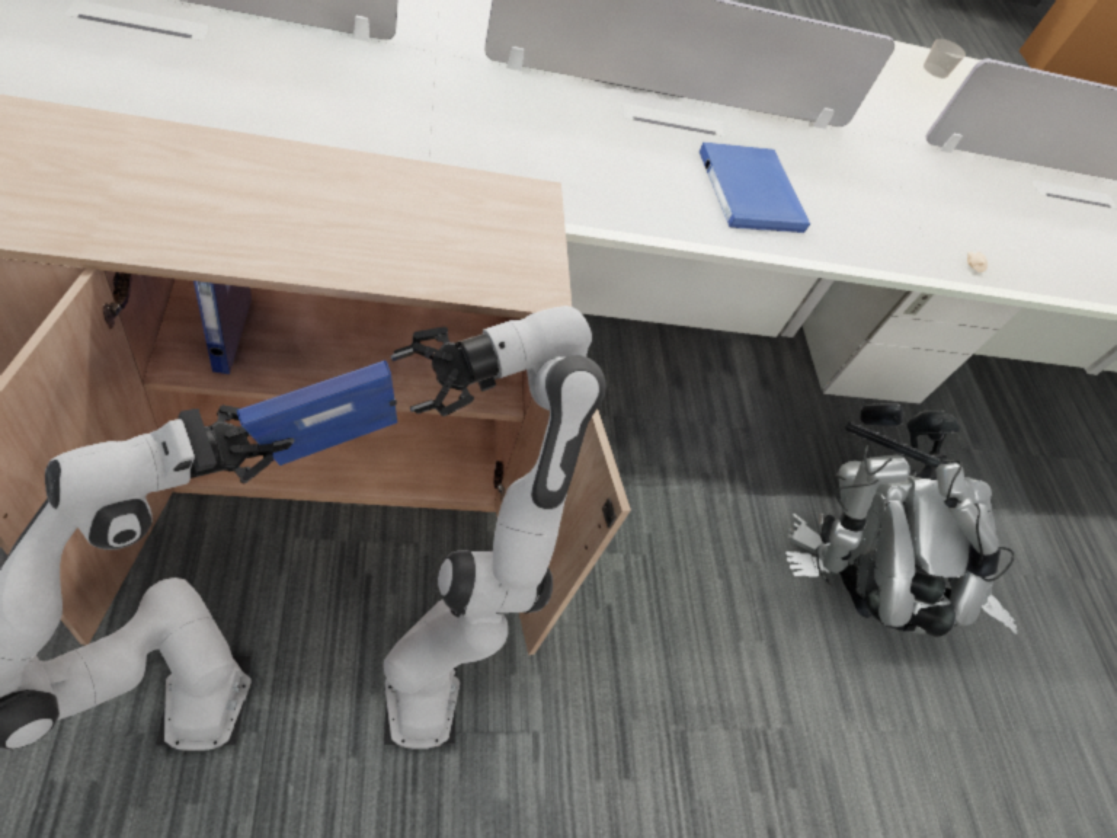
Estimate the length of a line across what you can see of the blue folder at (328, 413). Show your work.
Actual size ≈ 23.2 cm
Edges: (254, 439), (393, 392)
Size in pixels = √((393 − 254)² + (439 − 392)²) = 147 px
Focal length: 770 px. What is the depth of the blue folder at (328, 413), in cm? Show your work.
Depth = focal length × actual size ÷ size in pixels = 770 × 23.2 ÷ 147 = 121.5 cm
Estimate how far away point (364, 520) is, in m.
2.16
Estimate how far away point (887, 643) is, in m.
2.33
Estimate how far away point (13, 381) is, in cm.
123.2
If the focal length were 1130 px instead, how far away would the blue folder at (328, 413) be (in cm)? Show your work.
Depth = focal length × actual size ÷ size in pixels = 1130 × 23.2 ÷ 147 = 178.3 cm
